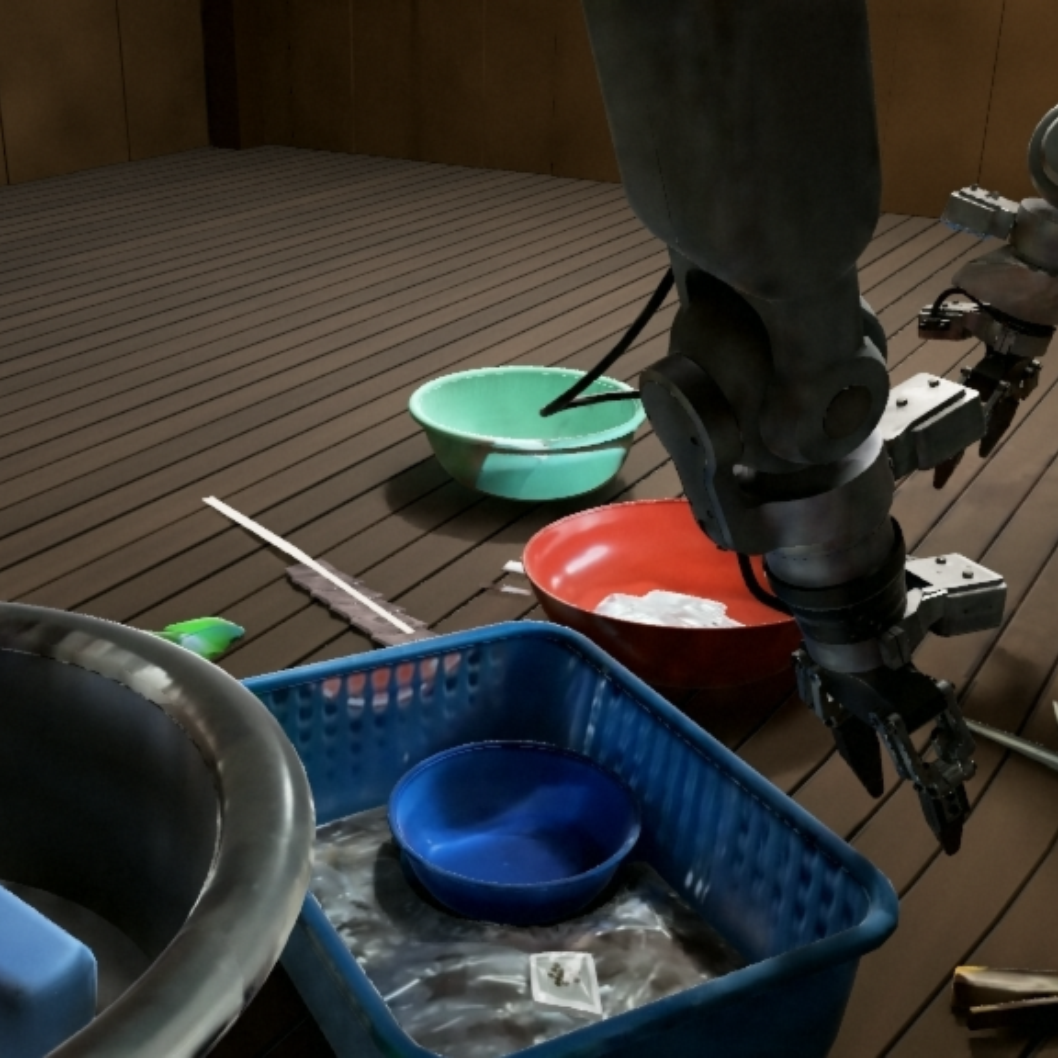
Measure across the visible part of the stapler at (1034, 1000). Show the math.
Physical size ≈ 3.4 cm
Edge pixels: (1034, 1022), (1036, 969)
Size in pixels = √((1036 - 1034)² + (1022 - 969)²) = 53 px
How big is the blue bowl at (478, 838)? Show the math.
Physical size ≈ 16.4 cm
Edge pixels: (391, 832), (641, 832)
Size in pixels = 641 - 391 = 250 px
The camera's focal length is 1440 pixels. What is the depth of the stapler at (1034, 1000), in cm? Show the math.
Distance = focal length × physical size / size in pixels = 1440 × 3.4 / 53 = 92.4 cm
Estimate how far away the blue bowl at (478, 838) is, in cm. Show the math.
Distance = focal length × physical size / size in pixels = 1440 × 16.4 / 250 = 94.5 cm
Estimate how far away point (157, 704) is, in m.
0.666
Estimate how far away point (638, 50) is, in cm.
53.2
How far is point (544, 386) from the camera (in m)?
1.751
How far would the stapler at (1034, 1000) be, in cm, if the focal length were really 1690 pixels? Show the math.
Distance = focal length × physical size / size in pixels = 1690 × 3.4 / 53 = 108.4 cm
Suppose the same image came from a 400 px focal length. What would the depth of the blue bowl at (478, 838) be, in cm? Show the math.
Distance = focal length × physical size / size in pixels = 400 × 16.4 / 250 = 26.2 cm
